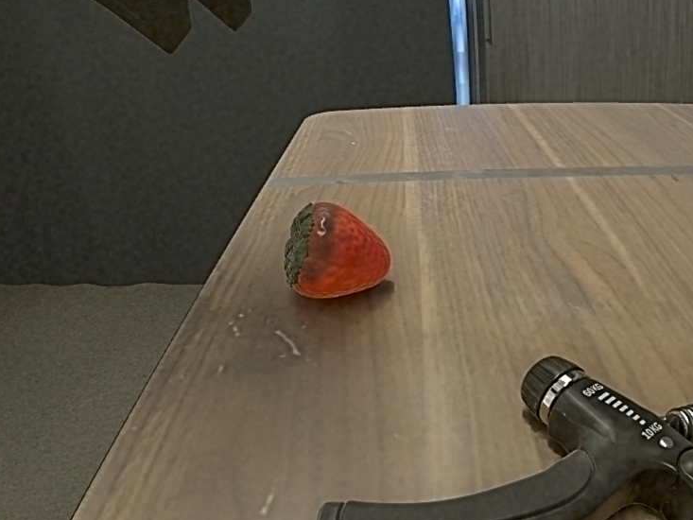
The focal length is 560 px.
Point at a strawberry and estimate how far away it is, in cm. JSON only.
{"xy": [336, 239], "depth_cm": 23.2}
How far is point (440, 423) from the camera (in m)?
0.175
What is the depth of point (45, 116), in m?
1.841
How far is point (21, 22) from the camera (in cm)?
170.7
